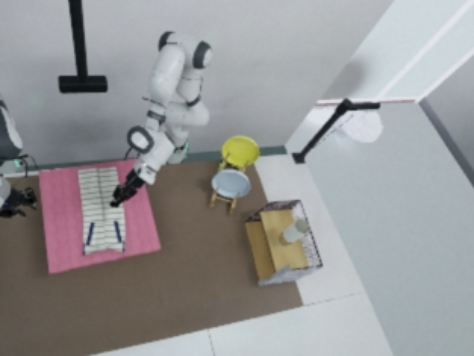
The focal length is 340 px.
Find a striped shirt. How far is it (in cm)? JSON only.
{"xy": [93, 194], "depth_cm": 146.3}
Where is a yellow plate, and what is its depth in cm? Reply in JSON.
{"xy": [238, 158], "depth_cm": 171.8}
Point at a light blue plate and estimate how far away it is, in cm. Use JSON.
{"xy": [230, 185], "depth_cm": 164.8}
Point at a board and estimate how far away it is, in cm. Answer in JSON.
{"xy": [64, 255], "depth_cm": 132.8}
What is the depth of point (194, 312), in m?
1.418
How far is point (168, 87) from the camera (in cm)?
125.8
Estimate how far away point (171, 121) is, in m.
1.565
